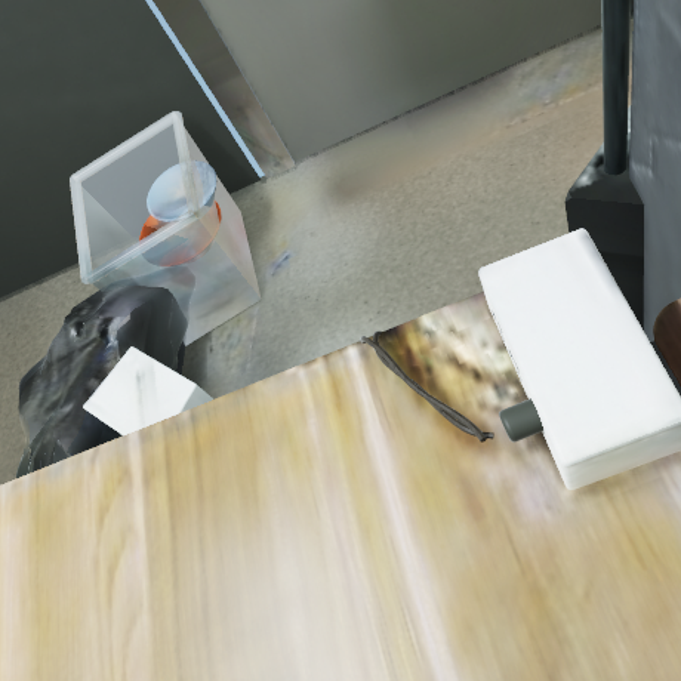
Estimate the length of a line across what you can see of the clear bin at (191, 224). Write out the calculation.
True span ≈ 43.7 cm
Edges: (104, 154), (211, 329)
Span in pixels = √((211 - 104)² + (329 - 154)²) = 205 px
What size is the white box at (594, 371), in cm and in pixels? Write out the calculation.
True span ≈ 14.4 cm
Edges: (539, 244), (635, 467)
Span in pixels = √((635 - 539)² + (467 - 244)²) = 243 px
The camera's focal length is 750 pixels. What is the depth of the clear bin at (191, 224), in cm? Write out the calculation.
Depth = focal length · true span / span in pixels = 750 · 43.7 / 205 = 159.9 cm
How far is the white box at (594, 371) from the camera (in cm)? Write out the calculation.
Depth = focal length · true span / span in pixels = 750 · 14.4 / 243 = 44.4 cm
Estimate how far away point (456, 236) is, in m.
1.653
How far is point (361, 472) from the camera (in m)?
0.475
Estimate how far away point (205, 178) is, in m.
1.598
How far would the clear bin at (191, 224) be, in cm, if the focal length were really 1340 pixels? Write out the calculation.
Depth = focal length · true span / span in pixels = 1340 · 43.7 / 205 = 285.6 cm
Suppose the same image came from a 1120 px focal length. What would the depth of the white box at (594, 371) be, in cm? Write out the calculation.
Depth = focal length · true span / span in pixels = 1120 · 14.4 / 243 = 66.4 cm
